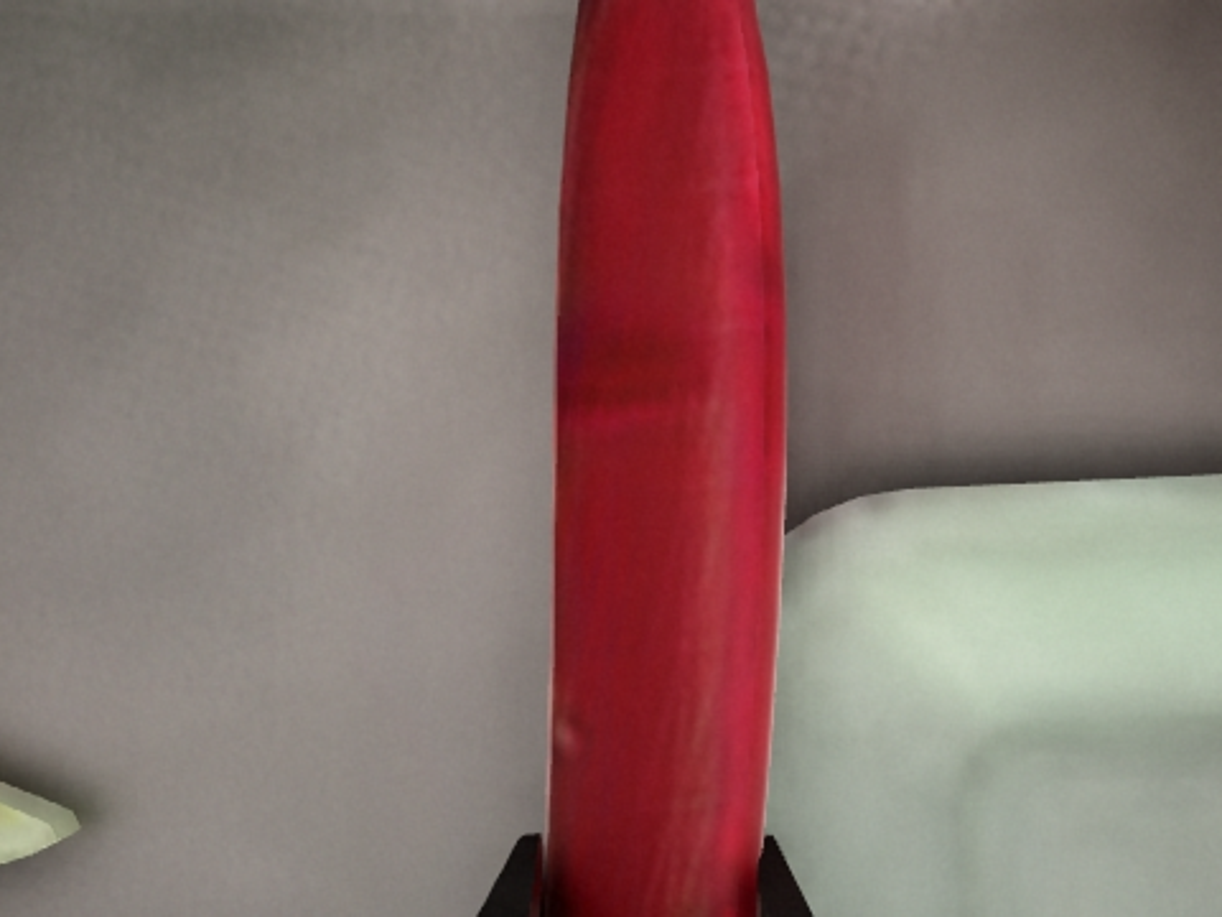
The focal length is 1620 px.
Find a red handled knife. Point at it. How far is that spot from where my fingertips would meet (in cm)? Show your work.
Where the fingertips would meet: at (649, 856), depth ≈ 14.0 cm
Red handled knife: at (670, 105), depth ≈ 12.7 cm
Forward = object depth - fingertip depth = 12.7 - 14.0 = -1.3 cm
Right of the fingertips ≈ 0.2 cm
Down from the fingertips ≈ -6.2 cm
Straight-line distance = √(forward² + right² + down²) = √((-1.3)² + 0.2² + (-6.2)²) = 6.3 cm
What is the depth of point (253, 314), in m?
0.19
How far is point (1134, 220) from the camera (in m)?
0.17
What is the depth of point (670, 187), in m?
0.13
